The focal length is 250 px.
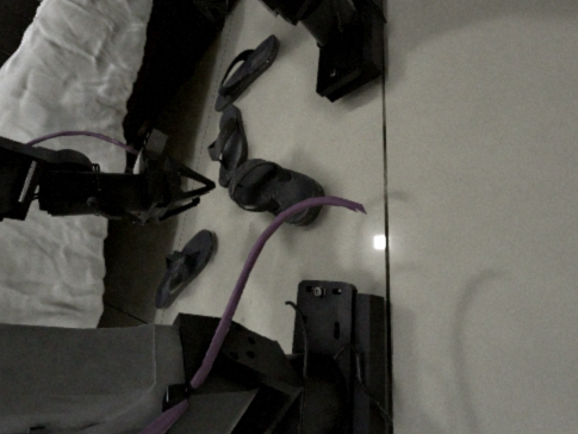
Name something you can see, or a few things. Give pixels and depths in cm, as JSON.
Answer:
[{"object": "textured black flip flop", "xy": [266, 179], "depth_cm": 46.5}, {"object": "smooth black flip flop", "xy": [260, 56], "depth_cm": 64.2}]

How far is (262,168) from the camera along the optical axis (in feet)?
1.584

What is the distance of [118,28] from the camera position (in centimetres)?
68.1

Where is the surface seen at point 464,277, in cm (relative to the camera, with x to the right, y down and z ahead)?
(15.1, 5.2, 22.9)

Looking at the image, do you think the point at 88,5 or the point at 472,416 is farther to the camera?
the point at 88,5

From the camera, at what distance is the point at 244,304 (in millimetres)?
427

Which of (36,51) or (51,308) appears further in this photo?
(36,51)

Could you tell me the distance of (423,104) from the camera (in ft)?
0.996

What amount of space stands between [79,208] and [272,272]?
273mm

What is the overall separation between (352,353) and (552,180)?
211mm

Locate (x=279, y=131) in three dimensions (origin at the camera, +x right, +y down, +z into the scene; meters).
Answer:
(-0.021, -0.171, 0.507)

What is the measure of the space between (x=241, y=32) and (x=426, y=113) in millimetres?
829

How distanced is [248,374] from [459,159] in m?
0.268

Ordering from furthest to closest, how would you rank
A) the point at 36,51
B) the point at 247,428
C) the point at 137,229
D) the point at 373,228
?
the point at 137,229 → the point at 36,51 → the point at 373,228 → the point at 247,428

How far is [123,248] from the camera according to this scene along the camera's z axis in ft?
4.023

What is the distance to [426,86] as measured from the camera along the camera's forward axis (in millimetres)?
308

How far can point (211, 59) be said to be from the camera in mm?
1048

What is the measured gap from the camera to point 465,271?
0.229 m
